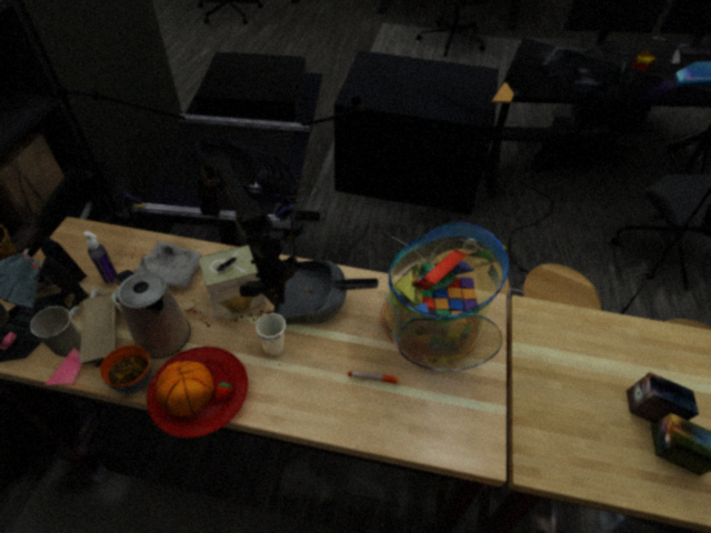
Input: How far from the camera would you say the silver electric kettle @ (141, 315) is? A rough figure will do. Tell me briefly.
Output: Its depth is about 1.3 m.
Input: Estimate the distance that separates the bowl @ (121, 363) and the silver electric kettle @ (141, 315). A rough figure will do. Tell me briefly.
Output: Estimated: 0.2 m.
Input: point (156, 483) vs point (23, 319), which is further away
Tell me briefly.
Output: Looks like point (156, 483).
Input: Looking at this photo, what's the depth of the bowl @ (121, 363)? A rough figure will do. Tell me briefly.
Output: The bowl @ (121, 363) sits about 1.4 m away.
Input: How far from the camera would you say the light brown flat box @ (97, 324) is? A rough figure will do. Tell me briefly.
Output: Estimated at 1.4 m.
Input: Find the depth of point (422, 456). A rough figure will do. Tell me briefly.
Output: Somewhere near 1.3 m.
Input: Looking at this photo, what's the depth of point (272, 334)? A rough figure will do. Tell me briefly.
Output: I'd say 1.4 m.
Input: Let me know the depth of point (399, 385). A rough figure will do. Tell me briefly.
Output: That's 1.4 m.
